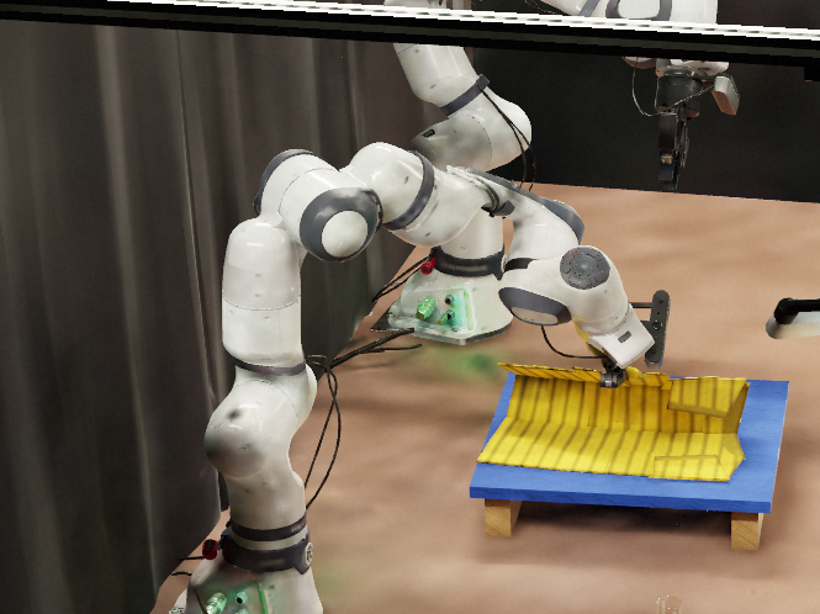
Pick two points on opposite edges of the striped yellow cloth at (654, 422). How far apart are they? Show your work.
Physical span ≈ 37.1 cm
Edge pixels: (506, 412), (738, 429)
Span in the image = √((738 - 506)² + (429 - 412)²) = 233 px
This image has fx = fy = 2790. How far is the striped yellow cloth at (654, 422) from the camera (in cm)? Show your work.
Distance from the camera = focal length × physical span / span in the image = 2790 × 37.1 / 233 = 444.2 cm
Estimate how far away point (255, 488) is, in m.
3.98
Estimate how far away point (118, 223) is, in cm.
395.7
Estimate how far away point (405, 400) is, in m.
4.79
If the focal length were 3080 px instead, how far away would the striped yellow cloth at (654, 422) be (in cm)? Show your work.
Distance from the camera = focal length × physical span / span in the image = 3080 × 37.1 / 233 = 490.4 cm
